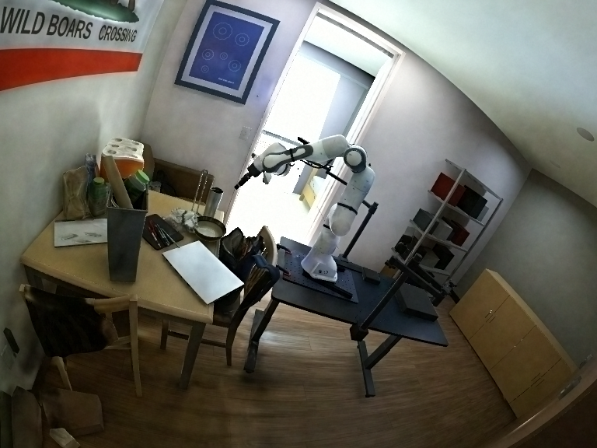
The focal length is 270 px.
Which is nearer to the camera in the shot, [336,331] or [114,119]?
[114,119]

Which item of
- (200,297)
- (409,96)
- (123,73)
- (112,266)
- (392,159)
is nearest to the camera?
(112,266)

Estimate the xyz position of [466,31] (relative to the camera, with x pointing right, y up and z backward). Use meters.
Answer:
(1.046, 1.196, -1.143)

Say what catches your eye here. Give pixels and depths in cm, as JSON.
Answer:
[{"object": "black jacket", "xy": [85, 334], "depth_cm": 71.6}, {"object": "silver laptop", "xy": [204, 271], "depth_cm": 115.6}, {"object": "wooden chair", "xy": [124, 316], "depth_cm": 107.4}, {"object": "white towel", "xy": [186, 224], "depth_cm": 133.1}, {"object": "steel tumbler", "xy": [211, 201], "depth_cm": 151.0}, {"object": "grey bin", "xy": [120, 260], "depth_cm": 84.4}]

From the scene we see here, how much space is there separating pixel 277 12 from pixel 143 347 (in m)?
2.649

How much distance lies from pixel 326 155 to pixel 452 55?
1.543 meters

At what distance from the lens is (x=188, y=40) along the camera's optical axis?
5.598ft

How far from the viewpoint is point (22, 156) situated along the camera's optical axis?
586mm

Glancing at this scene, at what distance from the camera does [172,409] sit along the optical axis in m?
1.159

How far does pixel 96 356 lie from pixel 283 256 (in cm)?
134.1

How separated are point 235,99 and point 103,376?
7.241 feet

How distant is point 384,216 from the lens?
2941 millimetres

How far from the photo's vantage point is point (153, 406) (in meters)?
1.116

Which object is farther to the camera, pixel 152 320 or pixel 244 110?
pixel 244 110

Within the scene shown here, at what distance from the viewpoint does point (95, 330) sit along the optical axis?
0.745 metres

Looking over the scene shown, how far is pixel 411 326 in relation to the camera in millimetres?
1467

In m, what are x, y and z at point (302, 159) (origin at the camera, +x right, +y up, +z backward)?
(0.020, 0.306, -1.247)

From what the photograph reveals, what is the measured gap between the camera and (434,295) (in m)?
0.832
